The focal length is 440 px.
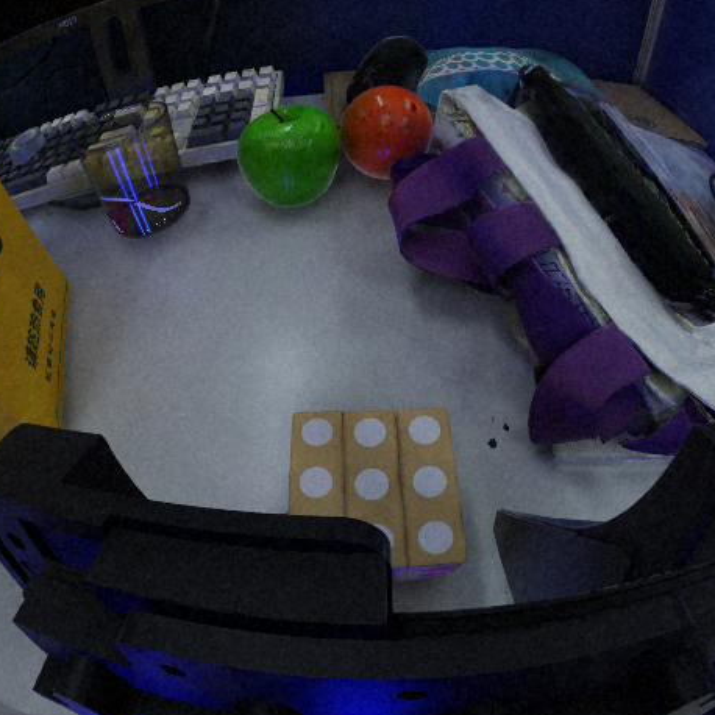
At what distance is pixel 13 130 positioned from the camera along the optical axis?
0.43 metres

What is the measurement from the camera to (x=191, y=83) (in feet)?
1.24

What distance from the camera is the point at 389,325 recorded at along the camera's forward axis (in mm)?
255

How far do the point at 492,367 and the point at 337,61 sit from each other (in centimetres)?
41.9

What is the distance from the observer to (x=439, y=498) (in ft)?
0.46

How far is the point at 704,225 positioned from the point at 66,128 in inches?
23.82

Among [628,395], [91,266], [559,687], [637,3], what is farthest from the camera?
[637,3]

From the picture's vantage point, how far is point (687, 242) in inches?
7.97

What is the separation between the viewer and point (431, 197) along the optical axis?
23.4 centimetres

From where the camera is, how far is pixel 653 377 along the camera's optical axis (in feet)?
0.58

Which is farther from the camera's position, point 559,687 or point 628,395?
point 628,395

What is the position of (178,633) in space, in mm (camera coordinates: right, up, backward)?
(-15, -23, -29)

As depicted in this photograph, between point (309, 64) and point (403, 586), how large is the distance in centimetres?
52.1

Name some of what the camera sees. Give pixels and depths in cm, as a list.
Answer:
- orange fruit (381, 133): 28.3 cm
- drinking glass (144, 200): 28.9 cm
- green apple (284, 150): 27.7 cm

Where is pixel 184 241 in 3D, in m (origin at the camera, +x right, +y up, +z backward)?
(-0.135, 0.086, -0.313)

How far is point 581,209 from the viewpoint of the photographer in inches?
8.80

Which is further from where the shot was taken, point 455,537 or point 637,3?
point 637,3

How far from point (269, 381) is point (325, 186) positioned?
16.2cm
